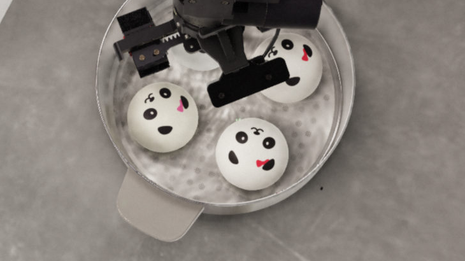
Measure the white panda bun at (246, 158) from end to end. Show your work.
Actual size: about 6.9 cm
Edges: (226, 179), (277, 128)
Size in pixels = sqrt((277 - 226)^2 + (179 - 128)^2) = 72 px
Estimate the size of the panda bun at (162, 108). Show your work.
Actual size: about 6.8 cm
Edges: (162, 82), (162, 152)
Size in pixels = 152 - 82 = 70 px
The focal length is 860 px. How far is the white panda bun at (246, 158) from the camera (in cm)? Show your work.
Depth = focal length * actual size / size in pixels = 860 * 6.9 / 72 = 82.4 cm
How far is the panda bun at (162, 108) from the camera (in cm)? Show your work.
Depth = focal length * actual size / size in pixels = 860 * 6.8 / 70 = 83.5 cm
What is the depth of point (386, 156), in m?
0.846
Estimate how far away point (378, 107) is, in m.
0.858
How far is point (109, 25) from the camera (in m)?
0.803
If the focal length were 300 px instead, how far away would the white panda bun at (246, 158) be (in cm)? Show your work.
Depth = focal length * actual size / size in pixels = 300 * 6.9 / 72 = 28.8 cm
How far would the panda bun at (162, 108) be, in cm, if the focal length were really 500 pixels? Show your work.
Depth = focal length * actual size / size in pixels = 500 * 6.8 / 70 = 48.6 cm
